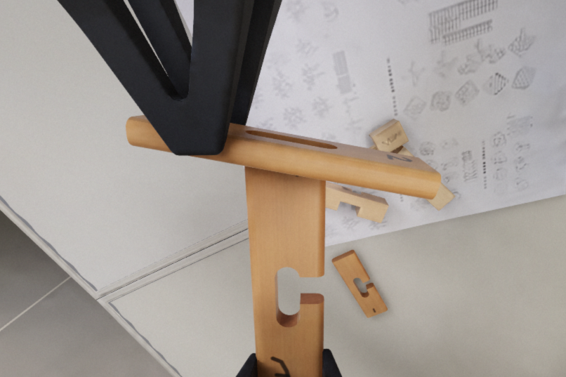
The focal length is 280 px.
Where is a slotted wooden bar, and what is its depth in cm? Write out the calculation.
Location: (373, 173)
Endpoints: (225, 142), (440, 181)
Apparent size = √((440 - 225)² + (181 - 142)²) = 219 px
True size ≈ 6.3 cm
Distance from the camera = focal length · true size / apparent size = 280 · 6.3 / 219 = 8.1 cm
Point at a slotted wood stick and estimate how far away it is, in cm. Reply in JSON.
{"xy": [368, 300], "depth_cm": 32.9}
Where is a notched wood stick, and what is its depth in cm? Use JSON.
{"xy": [293, 207], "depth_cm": 9.6}
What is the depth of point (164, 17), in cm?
9.2
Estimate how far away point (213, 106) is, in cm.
7.1
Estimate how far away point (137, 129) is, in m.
0.079
